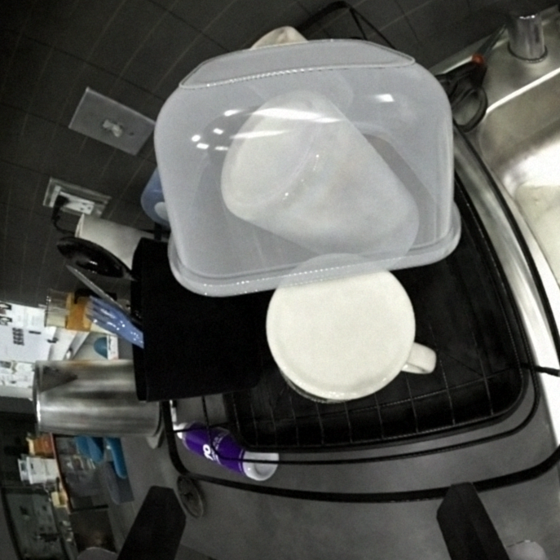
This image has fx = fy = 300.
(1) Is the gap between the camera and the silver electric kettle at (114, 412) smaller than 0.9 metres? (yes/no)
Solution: Yes.
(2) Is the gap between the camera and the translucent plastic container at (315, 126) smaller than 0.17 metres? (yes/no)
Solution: Yes.
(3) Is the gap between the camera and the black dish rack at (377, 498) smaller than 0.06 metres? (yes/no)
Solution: No.
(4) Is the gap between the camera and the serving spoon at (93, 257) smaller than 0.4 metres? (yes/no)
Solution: Yes.
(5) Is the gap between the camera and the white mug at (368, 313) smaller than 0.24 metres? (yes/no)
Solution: Yes.
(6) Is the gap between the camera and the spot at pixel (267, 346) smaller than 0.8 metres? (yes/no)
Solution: Yes.
